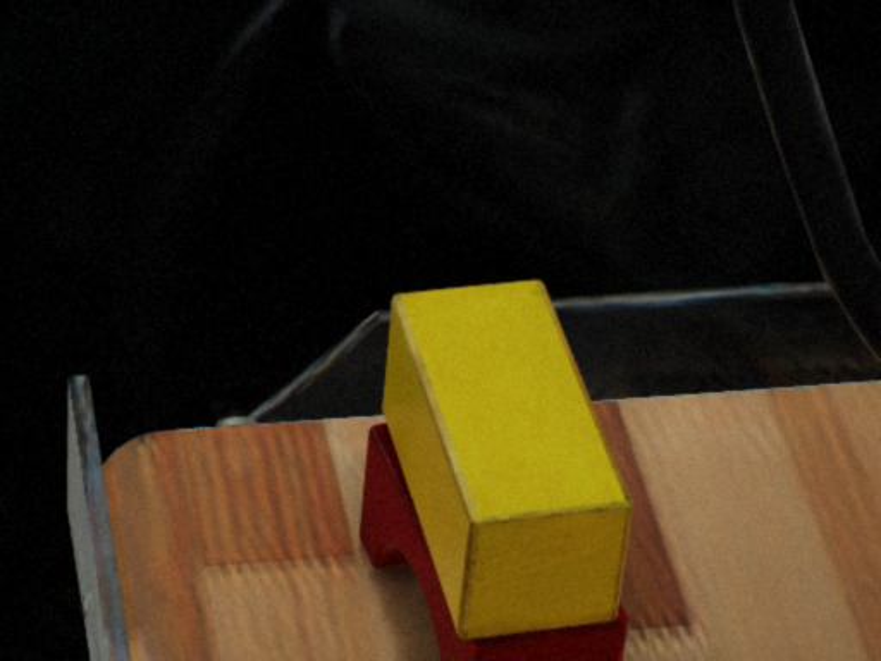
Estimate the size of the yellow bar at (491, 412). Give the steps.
Actual size ≈ 6.6 cm
Edges: (450, 288), (564, 626)
Size in the image = √((564 − 450)² + (626 − 288)²) = 357 px
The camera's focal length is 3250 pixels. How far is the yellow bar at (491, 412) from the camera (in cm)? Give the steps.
Depth = focal length × actual size ÷ size in the image = 3250 × 6.6 ÷ 357 = 60.1 cm
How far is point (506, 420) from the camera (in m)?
0.563
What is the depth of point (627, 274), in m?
0.814
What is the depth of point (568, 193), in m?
0.803
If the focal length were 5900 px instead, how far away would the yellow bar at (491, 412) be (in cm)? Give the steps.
Depth = focal length × actual size ÷ size in the image = 5900 × 6.6 ÷ 357 = 109.1 cm
